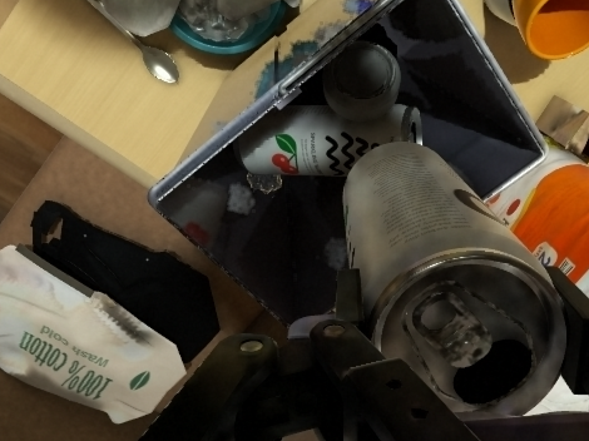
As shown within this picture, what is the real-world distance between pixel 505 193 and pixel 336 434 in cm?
58.0

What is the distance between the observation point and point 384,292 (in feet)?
0.46

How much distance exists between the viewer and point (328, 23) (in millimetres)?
410

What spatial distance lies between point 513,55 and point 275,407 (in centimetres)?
65.8

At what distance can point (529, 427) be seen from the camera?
9.1 cm

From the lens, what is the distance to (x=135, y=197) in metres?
1.04

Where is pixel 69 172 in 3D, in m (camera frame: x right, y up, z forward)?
(-0.394, 0.086, 1.016)

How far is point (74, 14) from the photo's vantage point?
2.050ft

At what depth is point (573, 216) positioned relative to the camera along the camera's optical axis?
0.52m

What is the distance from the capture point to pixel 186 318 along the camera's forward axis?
1.07 meters

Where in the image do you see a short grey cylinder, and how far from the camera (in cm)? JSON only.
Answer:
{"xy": [354, 70], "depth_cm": 38.9}

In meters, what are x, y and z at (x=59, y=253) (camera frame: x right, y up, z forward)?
(-0.421, -0.060, 1.043)

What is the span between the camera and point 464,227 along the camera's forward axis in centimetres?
14.2
